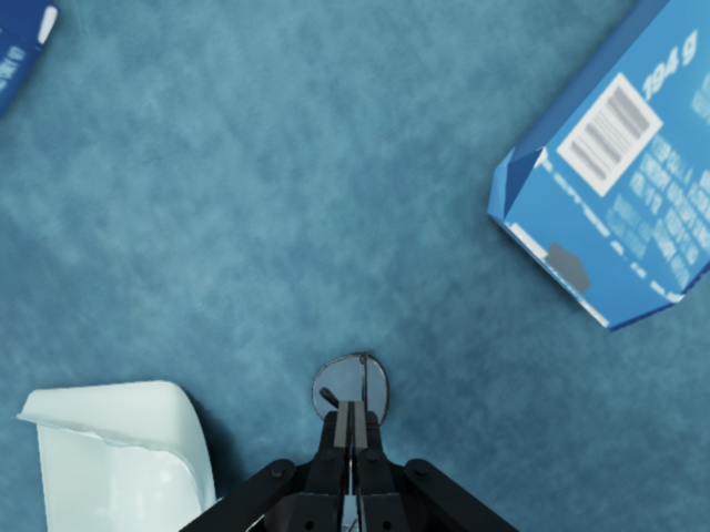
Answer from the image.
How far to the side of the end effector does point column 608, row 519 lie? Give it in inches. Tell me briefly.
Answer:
From here, 7.1 inches right.
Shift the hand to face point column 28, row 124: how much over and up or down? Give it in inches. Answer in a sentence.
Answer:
I'd say 7.6 inches left and 6.6 inches up.
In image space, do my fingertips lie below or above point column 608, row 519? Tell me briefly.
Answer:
The fingertips appear above point column 608, row 519 in the image.
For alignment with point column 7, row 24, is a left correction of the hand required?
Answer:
Yes
